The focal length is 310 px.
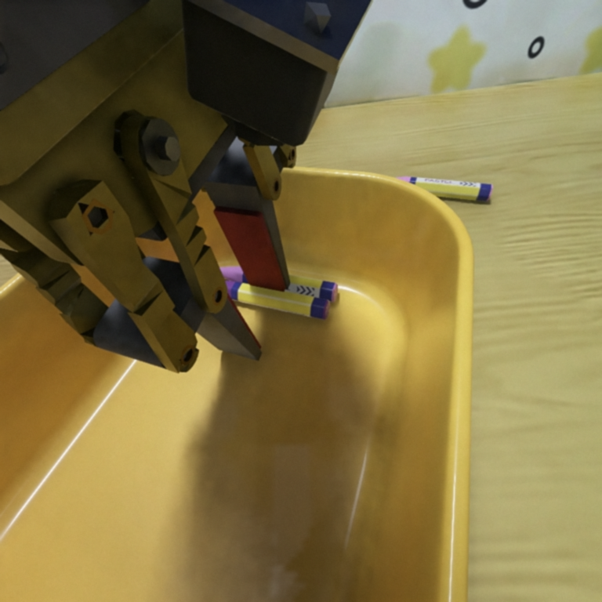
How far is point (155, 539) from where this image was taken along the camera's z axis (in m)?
0.114

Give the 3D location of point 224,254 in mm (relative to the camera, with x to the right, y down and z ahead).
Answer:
(-49, -30, 200)

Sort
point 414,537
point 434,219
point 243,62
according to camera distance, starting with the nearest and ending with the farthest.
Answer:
point 243,62, point 414,537, point 434,219

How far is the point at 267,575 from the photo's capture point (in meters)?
0.104

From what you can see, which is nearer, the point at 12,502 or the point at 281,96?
the point at 281,96

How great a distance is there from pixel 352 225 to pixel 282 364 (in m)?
0.078

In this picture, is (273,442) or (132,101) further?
(273,442)

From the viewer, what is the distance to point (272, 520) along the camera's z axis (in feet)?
0.373

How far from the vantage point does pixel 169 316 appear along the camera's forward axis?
0.080 meters

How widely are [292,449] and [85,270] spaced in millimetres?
121

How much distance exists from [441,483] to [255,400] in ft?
0.307

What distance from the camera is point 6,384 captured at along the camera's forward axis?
0.120 metres

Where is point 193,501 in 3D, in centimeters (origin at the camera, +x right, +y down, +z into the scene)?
(-4.2, 7.7, 12.0)

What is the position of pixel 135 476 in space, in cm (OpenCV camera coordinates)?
(-6.8, 7.2, 12.8)

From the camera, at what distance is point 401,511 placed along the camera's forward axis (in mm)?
86

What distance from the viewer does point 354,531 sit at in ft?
0.357

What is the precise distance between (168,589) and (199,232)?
118 millimetres

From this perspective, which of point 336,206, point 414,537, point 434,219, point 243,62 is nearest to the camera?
point 243,62

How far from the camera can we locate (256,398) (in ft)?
0.473

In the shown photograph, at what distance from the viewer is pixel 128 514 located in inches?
4.72

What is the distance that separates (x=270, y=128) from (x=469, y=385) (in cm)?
7.1

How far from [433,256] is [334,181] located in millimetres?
57
